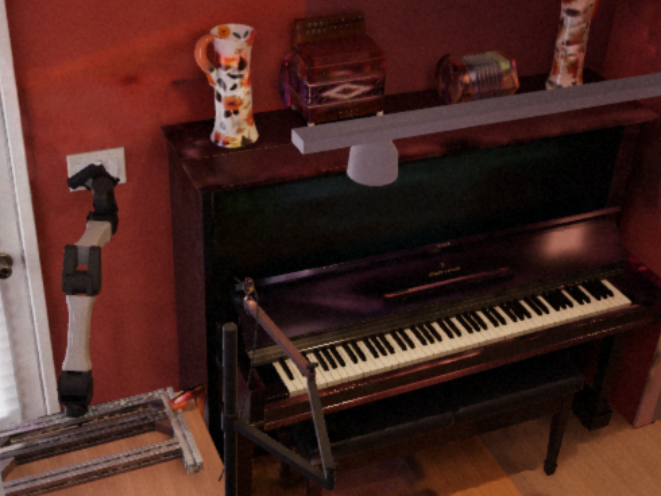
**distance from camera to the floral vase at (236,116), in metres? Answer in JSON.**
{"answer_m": 2.85}

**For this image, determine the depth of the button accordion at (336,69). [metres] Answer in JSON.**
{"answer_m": 2.94}

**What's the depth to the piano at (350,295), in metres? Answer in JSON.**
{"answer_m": 3.04}

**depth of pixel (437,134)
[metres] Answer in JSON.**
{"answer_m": 3.03}

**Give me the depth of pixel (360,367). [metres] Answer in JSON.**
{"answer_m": 2.96}

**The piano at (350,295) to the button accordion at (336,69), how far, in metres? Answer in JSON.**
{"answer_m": 0.69}

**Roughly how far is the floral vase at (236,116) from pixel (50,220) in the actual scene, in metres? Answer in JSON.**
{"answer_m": 0.68}

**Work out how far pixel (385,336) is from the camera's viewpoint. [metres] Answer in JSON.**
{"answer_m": 3.09}

